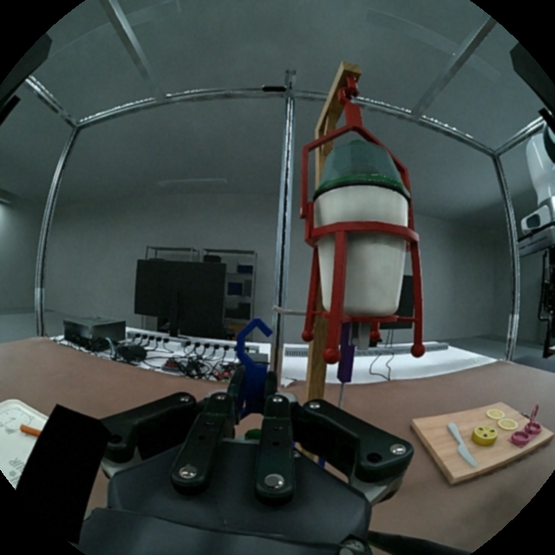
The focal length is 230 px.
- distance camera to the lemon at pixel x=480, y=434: 27.0 cm.
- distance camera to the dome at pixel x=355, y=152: 14.5 cm.
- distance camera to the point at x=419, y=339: 13.2 cm.
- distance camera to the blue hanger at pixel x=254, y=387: 13.6 cm.
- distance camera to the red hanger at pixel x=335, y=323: 12.8 cm.
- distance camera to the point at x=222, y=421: 7.9 cm.
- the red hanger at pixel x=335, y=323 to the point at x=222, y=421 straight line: 8.0 cm.
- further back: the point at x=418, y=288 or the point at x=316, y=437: The point at x=418, y=288.
